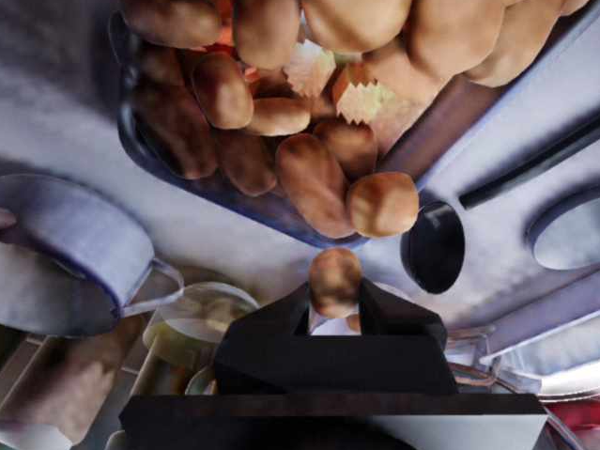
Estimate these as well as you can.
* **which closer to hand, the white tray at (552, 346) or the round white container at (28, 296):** the round white container
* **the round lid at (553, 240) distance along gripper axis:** 9 cm
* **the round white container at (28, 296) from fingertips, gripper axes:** left by 28 cm / down by 6 cm / forward by 8 cm
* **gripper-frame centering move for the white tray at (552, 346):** right by 29 cm / down by 20 cm
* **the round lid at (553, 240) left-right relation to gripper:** right
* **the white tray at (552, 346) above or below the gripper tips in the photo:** below
